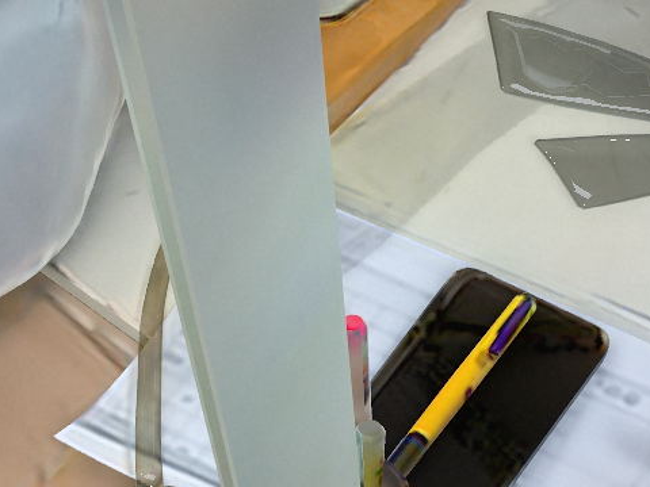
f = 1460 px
Need the closer of the spot at pixel (233, 261) and the spot at pixel (119, 444) to the camera.
Options: the spot at pixel (119, 444) | the spot at pixel (233, 261)
the spot at pixel (233, 261)
closer one? the spot at pixel (209, 211) / the yellow pen at (524, 309)
Options: the yellow pen at (524, 309) | the spot at pixel (209, 211)
the spot at pixel (209, 211)
Checking: how far is the spot at pixel (213, 2) from the yellow pen at (524, 309)?
Options: 45 centimetres | 83 centimetres
45 centimetres
